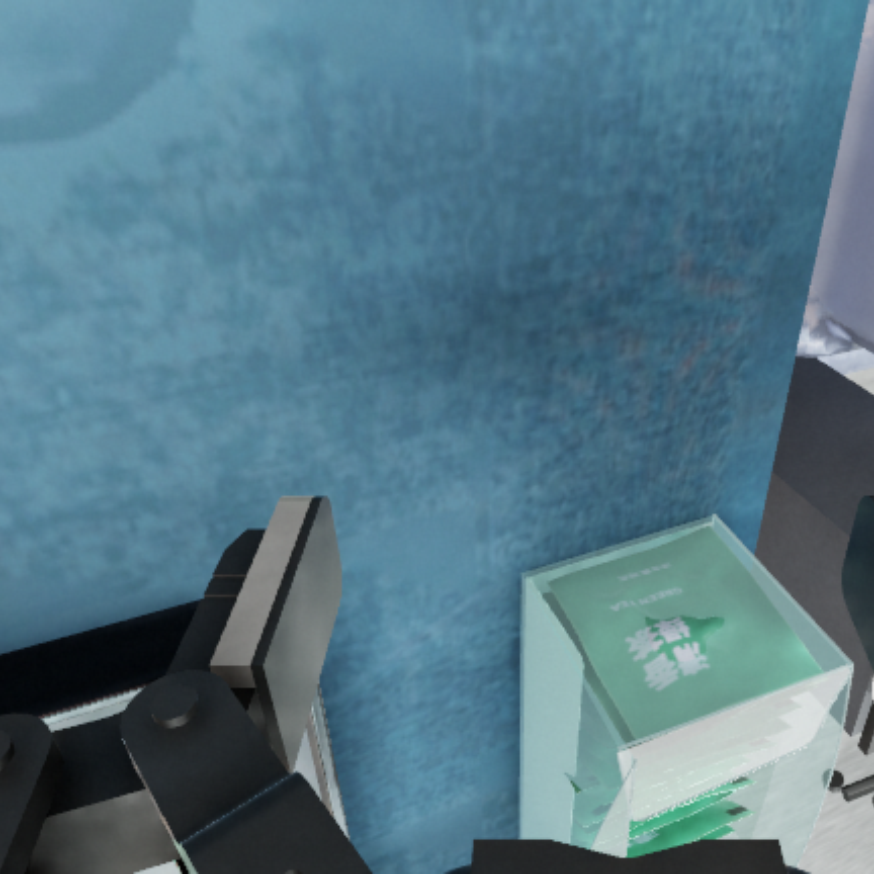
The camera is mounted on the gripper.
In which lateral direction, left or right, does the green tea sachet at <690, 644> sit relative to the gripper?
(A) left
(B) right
B
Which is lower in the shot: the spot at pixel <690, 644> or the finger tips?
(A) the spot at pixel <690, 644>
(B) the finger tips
A
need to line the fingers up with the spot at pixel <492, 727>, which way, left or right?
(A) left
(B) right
A
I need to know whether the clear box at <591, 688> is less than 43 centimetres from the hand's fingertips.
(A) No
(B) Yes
B
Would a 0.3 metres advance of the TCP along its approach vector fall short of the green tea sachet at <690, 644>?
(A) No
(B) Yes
A
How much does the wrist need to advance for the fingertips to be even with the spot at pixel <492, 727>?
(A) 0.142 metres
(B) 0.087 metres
A
